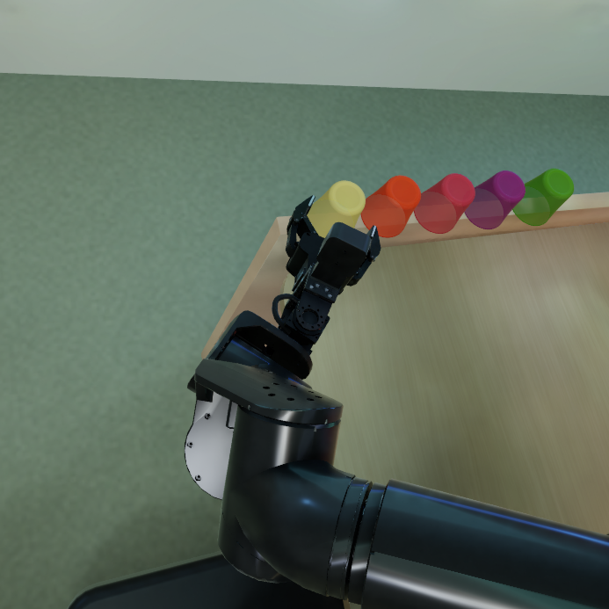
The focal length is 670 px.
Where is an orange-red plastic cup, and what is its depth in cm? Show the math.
Pixel: (402, 201)
Endpoints: (372, 194), (410, 216)
Apparent span = √((410 − 372)² + (216 − 194)²) = 44 px
True span ≈ 6.9 cm
Distance from the camera = focal length × true span ÷ apparent span = 670 × 6.9 ÷ 44 = 105.1 cm
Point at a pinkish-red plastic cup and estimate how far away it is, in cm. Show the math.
Pixel: (450, 199)
Endpoints: (424, 228), (463, 175)
Apparent span = √((463 − 424)² + (228 − 175)²) = 66 px
True span ≈ 10.3 cm
Distance from the camera = focal length × true span ÷ apparent span = 670 × 10.3 ÷ 66 = 104.6 cm
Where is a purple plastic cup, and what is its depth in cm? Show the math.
Pixel: (510, 186)
Endpoints: (472, 223), (515, 173)
Apparent span = √((515 − 472)² + (223 − 173)²) = 66 px
True span ≈ 10.4 cm
Distance from the camera = focal length × true span ÷ apparent span = 670 × 10.4 ÷ 66 = 105.6 cm
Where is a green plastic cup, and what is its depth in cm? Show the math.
Pixel: (543, 185)
Endpoints: (519, 219), (564, 171)
Apparent span = √((564 − 519)² + (219 − 171)²) = 66 px
True span ≈ 10.4 cm
Distance from the camera = focal length × true span ÷ apparent span = 670 × 10.4 ÷ 66 = 105.6 cm
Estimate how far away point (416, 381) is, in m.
1.030
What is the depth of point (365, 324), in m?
1.043
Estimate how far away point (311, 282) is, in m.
0.784
